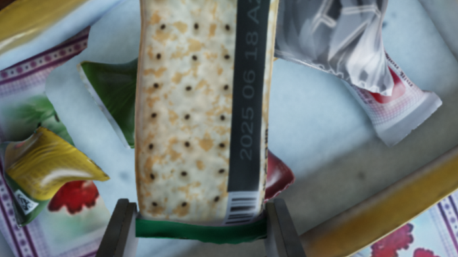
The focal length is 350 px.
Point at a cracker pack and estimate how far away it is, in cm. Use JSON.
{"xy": [191, 36], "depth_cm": 12.0}
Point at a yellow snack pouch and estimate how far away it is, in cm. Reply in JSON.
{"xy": [39, 158], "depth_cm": 18.9}
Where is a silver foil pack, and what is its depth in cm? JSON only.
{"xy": [343, 10], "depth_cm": 17.1}
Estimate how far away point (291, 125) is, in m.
0.213
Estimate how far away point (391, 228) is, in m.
0.174
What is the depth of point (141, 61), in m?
0.122
